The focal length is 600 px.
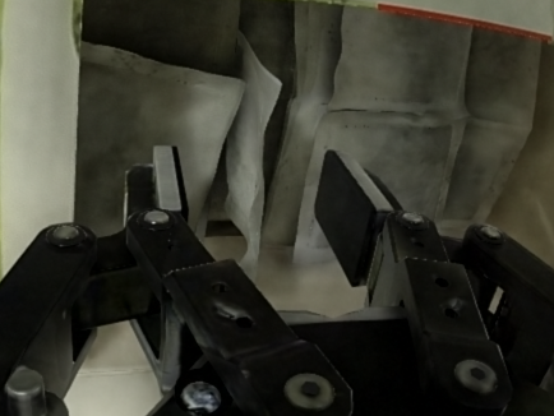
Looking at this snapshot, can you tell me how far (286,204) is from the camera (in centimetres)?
23.7

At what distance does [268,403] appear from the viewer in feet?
0.234

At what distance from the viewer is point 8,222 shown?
0.133 metres

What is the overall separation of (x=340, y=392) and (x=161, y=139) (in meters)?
0.132

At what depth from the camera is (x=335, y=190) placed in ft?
0.533

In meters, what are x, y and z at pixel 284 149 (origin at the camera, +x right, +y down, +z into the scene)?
(0.003, -0.022, 0.228)

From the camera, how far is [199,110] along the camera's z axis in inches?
7.34

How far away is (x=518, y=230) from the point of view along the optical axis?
0.991ft

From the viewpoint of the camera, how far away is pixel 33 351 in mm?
85

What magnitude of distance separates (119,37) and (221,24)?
0.033 metres

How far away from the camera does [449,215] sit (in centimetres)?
29.3

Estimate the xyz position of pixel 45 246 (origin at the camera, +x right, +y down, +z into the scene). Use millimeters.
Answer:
(-43, 7, 106)
